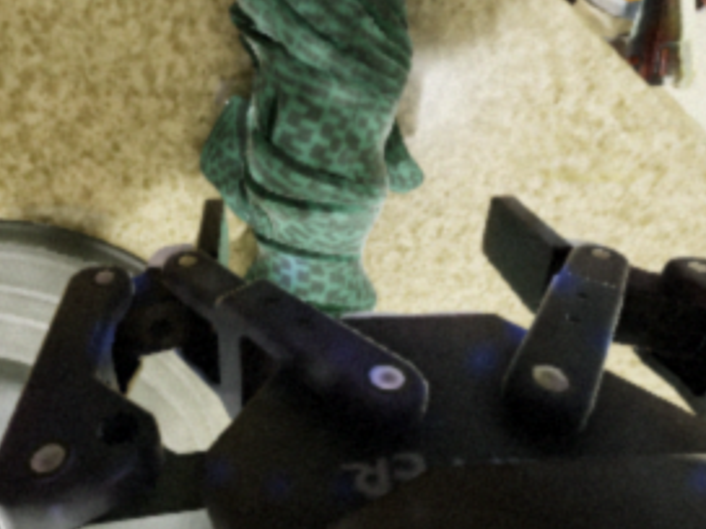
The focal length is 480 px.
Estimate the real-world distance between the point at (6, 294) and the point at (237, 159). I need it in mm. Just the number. 125
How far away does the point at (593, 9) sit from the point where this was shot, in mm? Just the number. 360
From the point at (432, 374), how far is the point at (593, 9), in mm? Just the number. 367
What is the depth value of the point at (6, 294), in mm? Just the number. 201
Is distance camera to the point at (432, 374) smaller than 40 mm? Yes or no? no
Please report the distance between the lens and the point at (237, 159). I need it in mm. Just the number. 209
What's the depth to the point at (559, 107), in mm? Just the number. 248
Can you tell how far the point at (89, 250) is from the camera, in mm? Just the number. 230
